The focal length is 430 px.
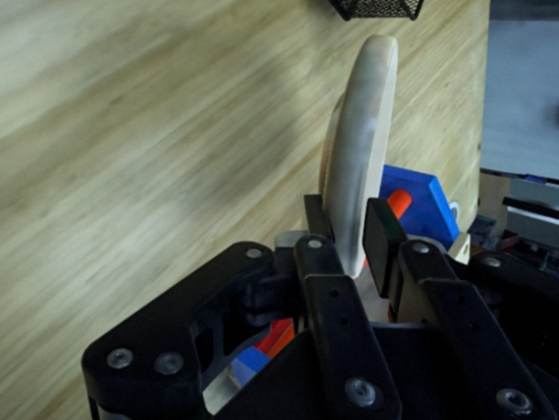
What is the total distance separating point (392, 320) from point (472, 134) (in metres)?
0.695

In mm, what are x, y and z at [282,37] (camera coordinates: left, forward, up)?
(-2, 332, 133)

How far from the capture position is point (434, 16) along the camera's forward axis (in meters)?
0.515

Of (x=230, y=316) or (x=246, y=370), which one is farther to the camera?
(x=246, y=370)

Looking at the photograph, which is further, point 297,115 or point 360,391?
point 297,115

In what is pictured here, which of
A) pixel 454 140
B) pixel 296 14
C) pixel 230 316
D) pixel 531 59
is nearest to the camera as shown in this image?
pixel 230 316

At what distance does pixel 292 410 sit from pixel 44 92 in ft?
0.673

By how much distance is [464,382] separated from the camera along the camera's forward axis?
0.080m

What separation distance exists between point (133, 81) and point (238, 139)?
0.323 ft

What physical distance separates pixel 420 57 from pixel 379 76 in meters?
0.408

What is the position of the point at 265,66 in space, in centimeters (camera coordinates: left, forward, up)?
(1.1, 32.8, 11.0)

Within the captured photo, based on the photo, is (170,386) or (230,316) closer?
(170,386)

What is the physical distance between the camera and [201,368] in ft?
0.355

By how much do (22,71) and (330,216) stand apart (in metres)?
0.167

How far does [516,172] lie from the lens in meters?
1.395

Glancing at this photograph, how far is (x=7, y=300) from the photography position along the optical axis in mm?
230

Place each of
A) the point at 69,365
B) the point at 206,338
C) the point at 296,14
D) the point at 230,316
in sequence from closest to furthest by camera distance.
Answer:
the point at 206,338 < the point at 230,316 < the point at 69,365 < the point at 296,14

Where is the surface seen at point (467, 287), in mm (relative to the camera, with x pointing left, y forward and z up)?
(-44, 104, -18)

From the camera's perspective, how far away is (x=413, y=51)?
1.647ft

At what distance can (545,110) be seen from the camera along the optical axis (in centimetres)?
118.3

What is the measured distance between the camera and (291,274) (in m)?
0.123

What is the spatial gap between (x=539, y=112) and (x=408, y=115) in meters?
0.866

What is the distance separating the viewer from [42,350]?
0.254 metres
